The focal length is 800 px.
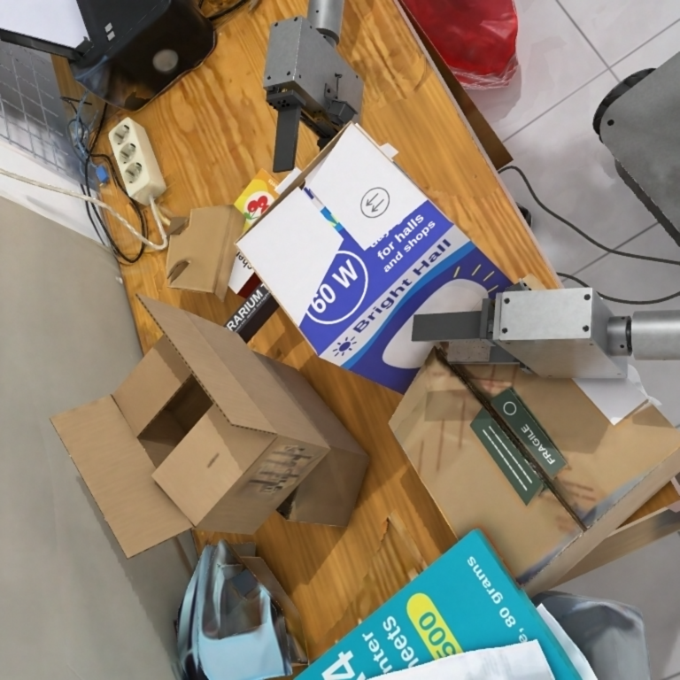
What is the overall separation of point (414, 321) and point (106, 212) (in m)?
0.818

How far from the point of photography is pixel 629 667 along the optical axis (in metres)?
0.760

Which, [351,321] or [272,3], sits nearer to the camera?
[351,321]

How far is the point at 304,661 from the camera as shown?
0.970 m

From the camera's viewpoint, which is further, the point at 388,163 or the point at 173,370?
the point at 173,370

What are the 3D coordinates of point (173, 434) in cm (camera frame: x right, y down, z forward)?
(-20.2, 11.4, 96.1)

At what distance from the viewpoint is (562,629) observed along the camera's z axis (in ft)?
2.474

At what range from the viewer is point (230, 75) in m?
1.322

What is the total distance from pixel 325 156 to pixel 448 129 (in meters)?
0.306

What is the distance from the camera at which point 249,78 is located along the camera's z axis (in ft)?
4.261

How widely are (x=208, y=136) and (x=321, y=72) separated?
0.430 m

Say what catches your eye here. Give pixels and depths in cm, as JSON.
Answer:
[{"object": "open brown carton", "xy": [212, 444], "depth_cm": 81.9}, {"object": "brown cardboard packaging", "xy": [189, 258], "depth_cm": 112.3}, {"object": "black printer", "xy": [138, 72], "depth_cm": 133.9}, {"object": "cream power strip", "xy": [129, 148], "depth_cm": 136.1}]

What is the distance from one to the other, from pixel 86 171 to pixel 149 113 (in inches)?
5.89

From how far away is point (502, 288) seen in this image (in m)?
0.875

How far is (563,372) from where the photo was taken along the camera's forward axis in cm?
77.0

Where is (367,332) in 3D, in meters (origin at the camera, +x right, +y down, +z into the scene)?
(0.027, -0.007, 0.786)

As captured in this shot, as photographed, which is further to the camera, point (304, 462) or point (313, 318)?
point (304, 462)

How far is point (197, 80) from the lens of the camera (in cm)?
136.1
